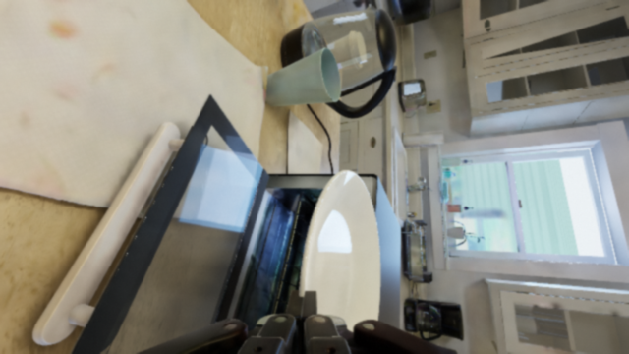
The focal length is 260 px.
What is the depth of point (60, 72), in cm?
22.5
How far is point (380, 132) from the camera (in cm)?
172.8
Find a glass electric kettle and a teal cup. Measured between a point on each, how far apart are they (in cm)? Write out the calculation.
Glass electric kettle: at (366, 46), depth ~ 48.5 cm
Teal cup: at (298, 77), depth ~ 43.6 cm
Difference across the image ~ 14.2 cm
Depth difference = 48.5 - 43.6 = 4.9 cm
Distance = sqrt(difference across the image**2 + depth difference**2) = sqrt(14.2**2 + 4.9**2) = 15.0 cm
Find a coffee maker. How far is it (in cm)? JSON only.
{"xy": [453, 329], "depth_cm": 153.0}
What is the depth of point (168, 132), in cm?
27.3
